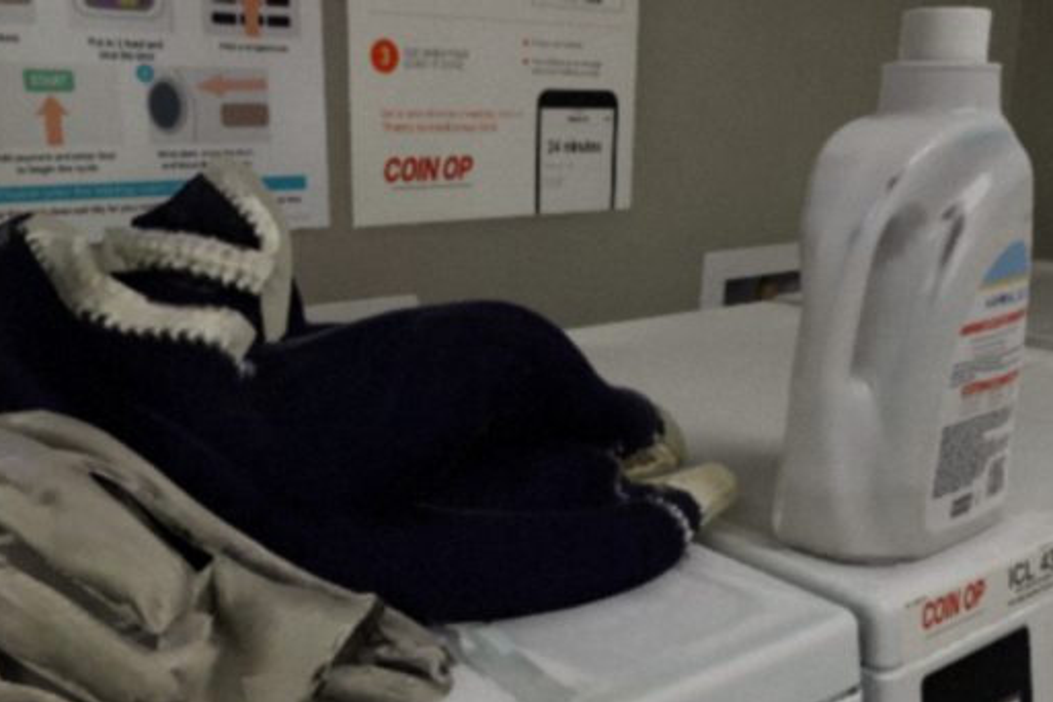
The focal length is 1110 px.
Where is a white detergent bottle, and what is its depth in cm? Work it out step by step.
Location: (873, 265)
Edges: (885, 562), (933, 61)
Apparent size = √((933 − 885)² + (562 − 61)²) = 503 px
Physical size ≈ 27.2 cm
Distance from the camera = focal length × physical size / apparent size = 1110 × 27.2 / 503 = 60.0 cm
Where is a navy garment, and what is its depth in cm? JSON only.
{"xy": [452, 448], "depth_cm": 54.7}
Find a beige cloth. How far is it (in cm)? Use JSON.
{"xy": [115, 616], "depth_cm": 46.0}
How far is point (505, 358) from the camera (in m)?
0.56
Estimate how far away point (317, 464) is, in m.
0.52
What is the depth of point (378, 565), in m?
0.51
